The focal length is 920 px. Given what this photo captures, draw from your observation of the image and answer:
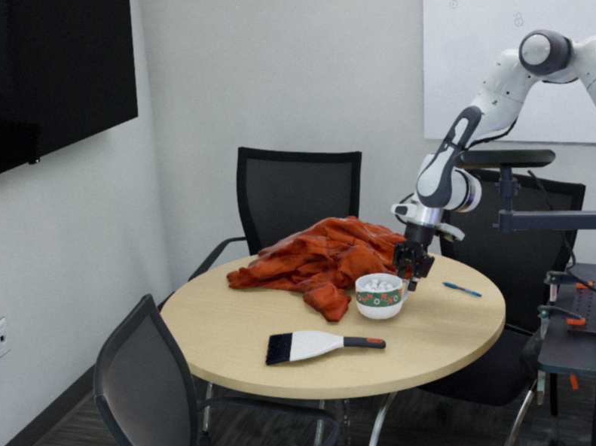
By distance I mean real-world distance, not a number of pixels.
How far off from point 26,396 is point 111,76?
1.14m

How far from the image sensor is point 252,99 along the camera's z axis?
371.7cm

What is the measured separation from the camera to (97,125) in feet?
10.43

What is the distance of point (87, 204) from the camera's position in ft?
11.28

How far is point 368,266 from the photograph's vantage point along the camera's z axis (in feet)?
8.10

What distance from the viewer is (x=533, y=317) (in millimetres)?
2810

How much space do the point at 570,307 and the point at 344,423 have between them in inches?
29.75

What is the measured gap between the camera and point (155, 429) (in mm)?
1879

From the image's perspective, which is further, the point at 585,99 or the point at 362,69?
the point at 362,69

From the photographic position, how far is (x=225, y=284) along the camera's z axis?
2.61m

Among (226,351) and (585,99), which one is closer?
(226,351)

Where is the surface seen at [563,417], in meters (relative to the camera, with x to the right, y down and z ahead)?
(0.911, 0.668, 3.114)

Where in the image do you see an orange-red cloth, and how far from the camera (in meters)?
(329, 256), 2.531 meters

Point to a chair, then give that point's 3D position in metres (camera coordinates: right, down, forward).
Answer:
(145, 396), at (-0.317, 0.361, 1.899)

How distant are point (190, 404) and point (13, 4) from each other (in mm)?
1362

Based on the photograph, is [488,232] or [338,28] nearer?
[488,232]

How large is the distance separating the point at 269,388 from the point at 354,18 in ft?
6.08

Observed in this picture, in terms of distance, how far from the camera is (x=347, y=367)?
210.0cm

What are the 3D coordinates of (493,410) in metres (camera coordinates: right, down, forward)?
(0.684, 0.658, 3.184)
